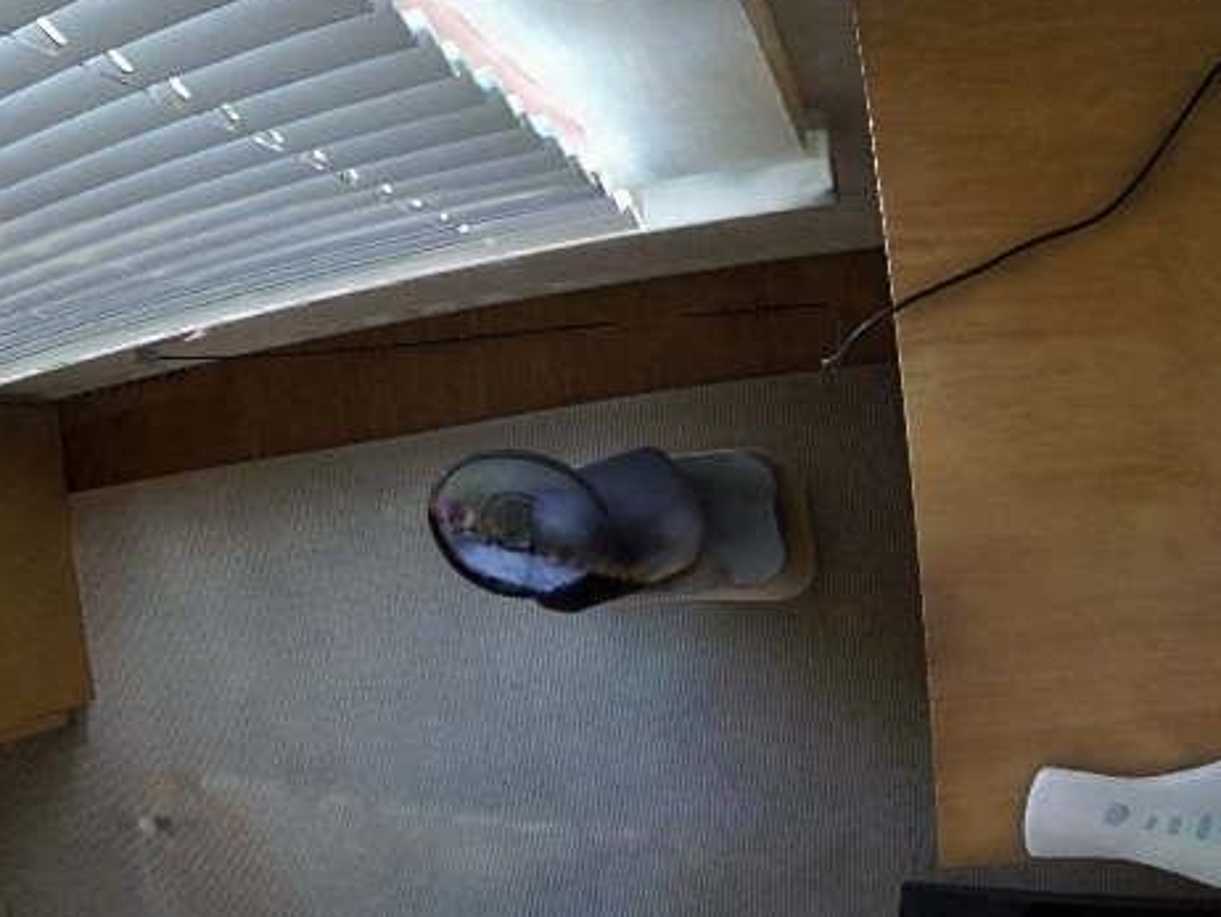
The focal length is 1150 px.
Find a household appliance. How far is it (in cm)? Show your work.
Position in the image: (714, 540)
Endpoints: (433, 534), (808, 522)
Span in the image = sqrt((808 - 433)**2 + (534 - 522)**2) = 375 px
True span ~ 39.2 cm
Distance from the camera = focal length * true span / span in the image = 1150 * 39.2 / 375 = 120.2 cm
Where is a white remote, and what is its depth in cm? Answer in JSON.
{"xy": [1203, 833], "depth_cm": 53.0}
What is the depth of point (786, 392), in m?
1.326
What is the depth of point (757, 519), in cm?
116.4
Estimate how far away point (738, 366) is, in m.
1.339
